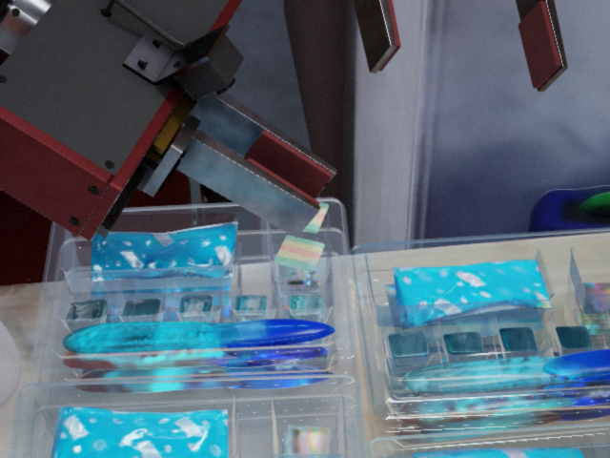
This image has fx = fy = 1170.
Need depth of the point at x=602, y=364 from the camera.
A. 54.4 centimeters B. 79.0 centimeters
-> A
Which is nearer to us in this shot, the point at x=576, y=219 or the point at x=422, y=301?
A. the point at x=576, y=219 B. the point at x=422, y=301
-> B
Is the separation between the point at x=114, y=176 and the camera under 30 centimeters?
A. Yes B. No
-> B
What's the distance to the point at x=523, y=293 from the camera position?
A. 58.5 centimeters B. 33.5 centimeters
-> A
depth from camera for the point at x=453, y=281
A. 404.1 centimeters B. 59.4 centimeters C. 112.6 centimeters D. 213.3 centimeters
-> B
Range to the point at x=372, y=11?
A. 17.9 centimeters B. 107.6 centimeters C. 59.2 centimeters D. 32.6 centimeters
-> C
